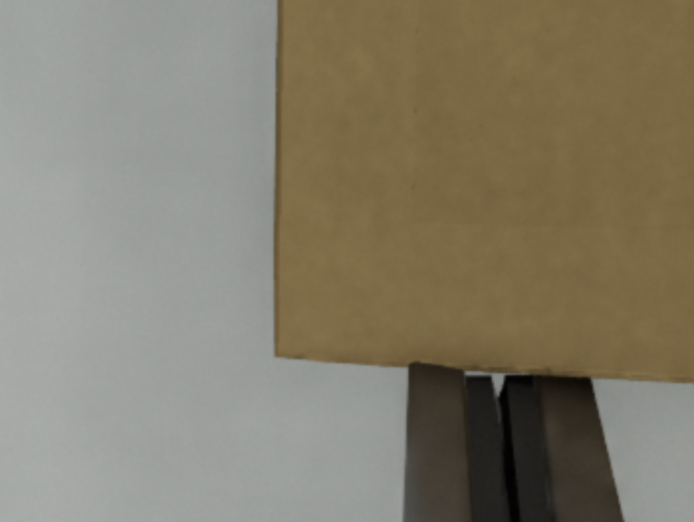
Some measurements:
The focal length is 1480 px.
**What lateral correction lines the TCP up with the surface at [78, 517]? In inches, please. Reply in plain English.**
Seen from the wrist camera, the surface at [78, 517] is offset from the fingertips by 1.7 in to the left.

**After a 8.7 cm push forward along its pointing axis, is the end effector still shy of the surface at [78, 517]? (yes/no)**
No.

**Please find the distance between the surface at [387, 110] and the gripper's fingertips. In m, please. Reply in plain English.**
From the fingertips, the distance to the surface at [387, 110] comes to 0.030 m.

